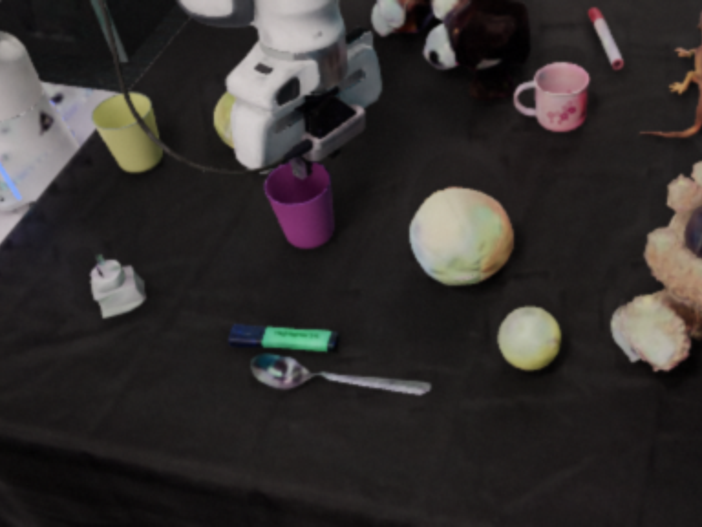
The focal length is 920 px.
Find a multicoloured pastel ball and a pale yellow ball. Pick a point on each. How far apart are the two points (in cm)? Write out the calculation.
Multicoloured pastel ball: pixel (472, 238), depth ≈ 95.7 cm
Pale yellow ball: pixel (525, 348), depth ≈ 90.0 cm
Gap across the image ≈ 12.0 cm
Depth gap = 95.7 − 90.0 = 5.7 cm
Straight-line distance = √(gap across the image² + depth gap²) = √(12.0² + 5.7²) = 13.3 cm
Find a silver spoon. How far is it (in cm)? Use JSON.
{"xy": [278, 365], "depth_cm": 96.2}
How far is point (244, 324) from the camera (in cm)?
101.7
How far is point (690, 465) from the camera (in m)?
0.853
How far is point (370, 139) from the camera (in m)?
1.218
